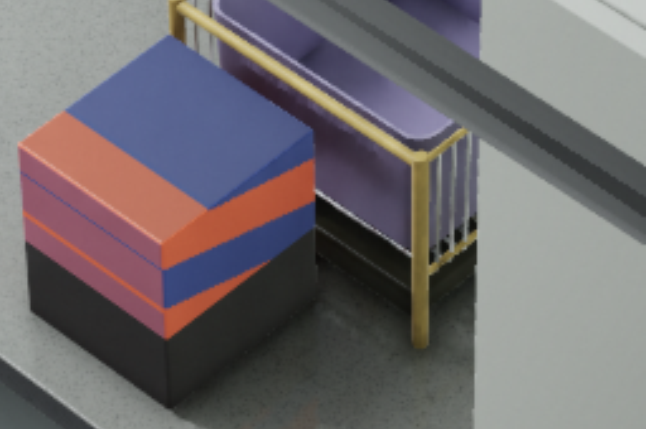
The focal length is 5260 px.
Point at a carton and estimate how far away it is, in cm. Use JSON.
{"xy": [200, 215], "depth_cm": 428.7}
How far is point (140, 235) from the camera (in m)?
4.284
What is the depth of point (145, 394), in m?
4.426
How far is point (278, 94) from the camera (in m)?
4.435
